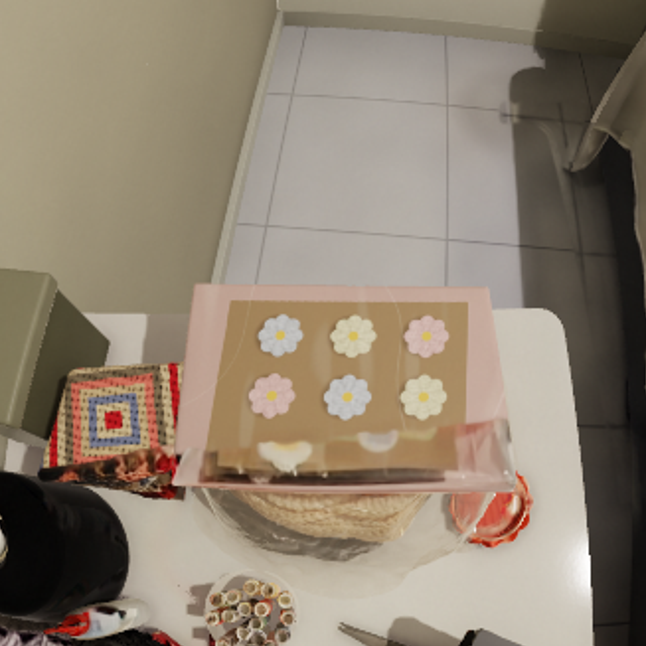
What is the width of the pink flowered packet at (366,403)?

0.168 m.

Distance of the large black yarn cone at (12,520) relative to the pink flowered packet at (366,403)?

0.289 m.

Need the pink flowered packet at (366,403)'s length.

0.254 m.

